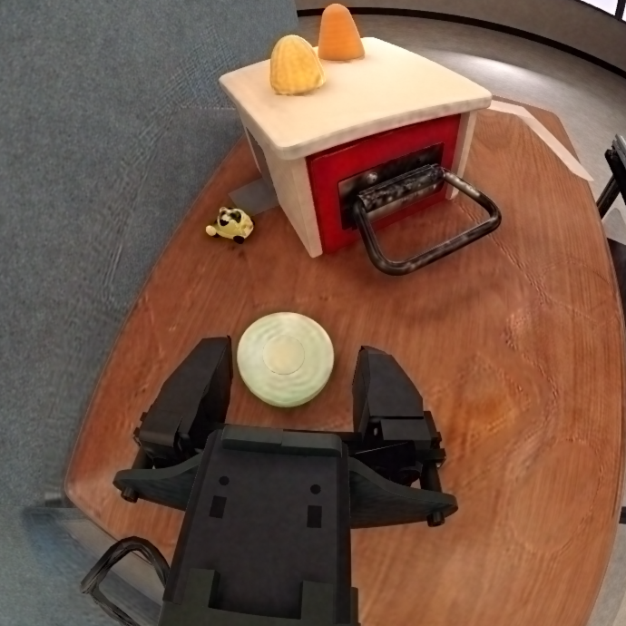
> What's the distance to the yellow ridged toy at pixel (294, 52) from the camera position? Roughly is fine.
Approx. 6 in
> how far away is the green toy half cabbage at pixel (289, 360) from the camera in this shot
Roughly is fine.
Approx. 6 in
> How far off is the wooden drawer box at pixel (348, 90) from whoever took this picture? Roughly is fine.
Approx. 6 in
